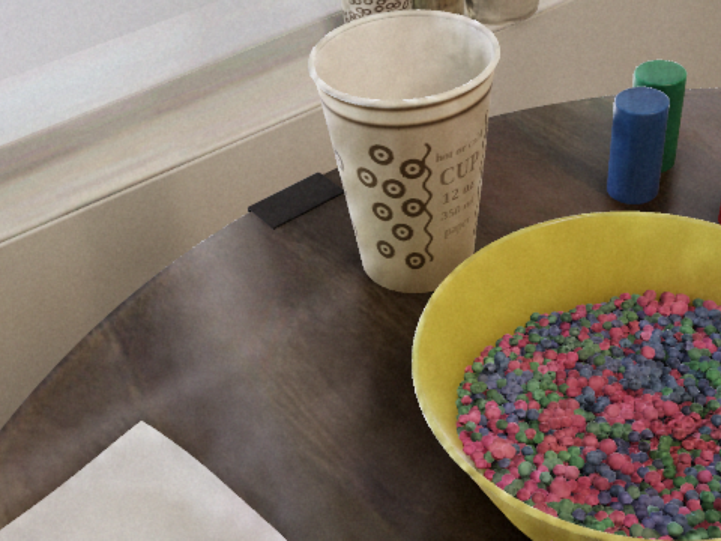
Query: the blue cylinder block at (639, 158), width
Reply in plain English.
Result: Looks like 28 mm.
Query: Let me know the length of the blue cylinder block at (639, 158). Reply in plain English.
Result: 65 mm.
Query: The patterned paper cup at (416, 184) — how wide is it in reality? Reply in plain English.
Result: I'd say 74 mm.
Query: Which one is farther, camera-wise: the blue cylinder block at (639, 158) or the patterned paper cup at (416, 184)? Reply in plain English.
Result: The blue cylinder block, by depth.
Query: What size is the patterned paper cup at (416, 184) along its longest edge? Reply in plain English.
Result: 139 mm, roughly.
